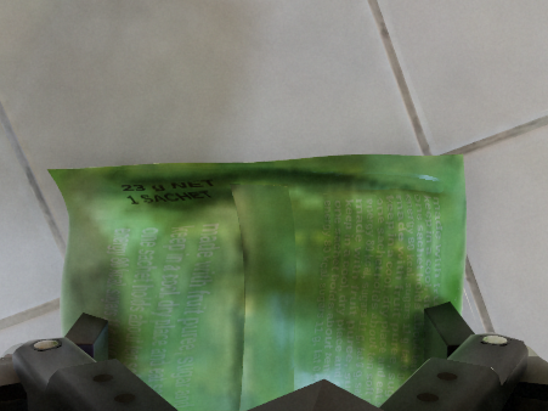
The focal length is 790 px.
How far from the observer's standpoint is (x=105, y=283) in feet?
0.56

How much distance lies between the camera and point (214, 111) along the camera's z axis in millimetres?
228

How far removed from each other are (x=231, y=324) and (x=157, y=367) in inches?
0.71

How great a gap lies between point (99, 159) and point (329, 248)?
91 millimetres

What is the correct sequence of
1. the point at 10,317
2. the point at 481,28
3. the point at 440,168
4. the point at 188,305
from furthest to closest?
the point at 10,317 → the point at 481,28 → the point at 440,168 → the point at 188,305

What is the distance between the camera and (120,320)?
0.552ft

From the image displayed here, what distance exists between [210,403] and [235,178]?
4.9cm

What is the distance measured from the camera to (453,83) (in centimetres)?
22.6

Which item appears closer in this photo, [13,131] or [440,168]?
[440,168]

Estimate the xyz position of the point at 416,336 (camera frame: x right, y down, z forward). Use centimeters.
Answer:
(3.2, 2.9, 17.9)

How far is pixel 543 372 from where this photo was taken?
5.87 inches

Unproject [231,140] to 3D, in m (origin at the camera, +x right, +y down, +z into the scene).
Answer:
(-0.012, -0.019, 0.230)

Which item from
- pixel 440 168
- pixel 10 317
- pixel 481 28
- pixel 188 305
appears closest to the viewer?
pixel 188 305

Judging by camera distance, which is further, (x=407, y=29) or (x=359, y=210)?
(x=407, y=29)

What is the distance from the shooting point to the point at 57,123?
230 millimetres

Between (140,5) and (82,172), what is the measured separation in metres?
0.07

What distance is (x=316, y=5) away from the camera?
0.22 meters

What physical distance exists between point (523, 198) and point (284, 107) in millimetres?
75

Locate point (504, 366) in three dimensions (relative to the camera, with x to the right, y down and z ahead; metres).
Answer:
(0.040, 0.028, 0.138)

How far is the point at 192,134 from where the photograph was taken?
0.23m

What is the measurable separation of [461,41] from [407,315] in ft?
0.28

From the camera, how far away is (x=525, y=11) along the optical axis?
22.0cm

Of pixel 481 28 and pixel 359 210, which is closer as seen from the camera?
pixel 359 210
